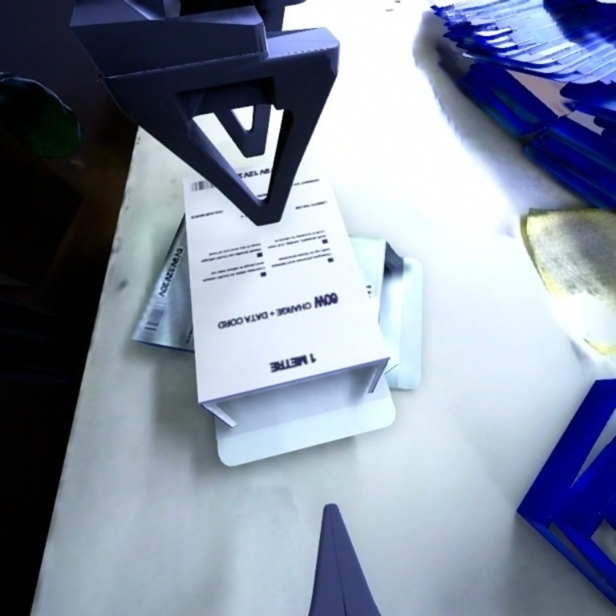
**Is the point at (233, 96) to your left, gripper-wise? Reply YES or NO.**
YES

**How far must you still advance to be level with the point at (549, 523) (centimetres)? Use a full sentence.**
Moving straight along its axis, the tool tip reaches the level of the point at (549, 523) after 1.5 cm.

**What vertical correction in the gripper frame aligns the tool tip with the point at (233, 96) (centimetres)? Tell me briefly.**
Move the gripper 14.5 cm up.

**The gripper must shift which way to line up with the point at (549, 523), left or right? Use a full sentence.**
For alignment with the point at (549, 523), the direction of travel is right.

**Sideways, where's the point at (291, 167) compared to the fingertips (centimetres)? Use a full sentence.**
The side-to-side move that centers the gripper on the point at (291, 167) is 1.6 cm to the left.

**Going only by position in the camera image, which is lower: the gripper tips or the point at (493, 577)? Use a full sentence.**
In the camera image, the point at (493, 577) appears lower than the gripper tips.

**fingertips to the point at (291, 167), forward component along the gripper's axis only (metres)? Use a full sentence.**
The fingertips would draw even with the point at (291, 167) after a forward move of 0.057 m.

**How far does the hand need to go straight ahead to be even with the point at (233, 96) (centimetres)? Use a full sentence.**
The axial distance from the jaws to the point at (233, 96) is 3.4 cm.

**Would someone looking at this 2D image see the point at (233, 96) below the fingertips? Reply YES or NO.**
NO.

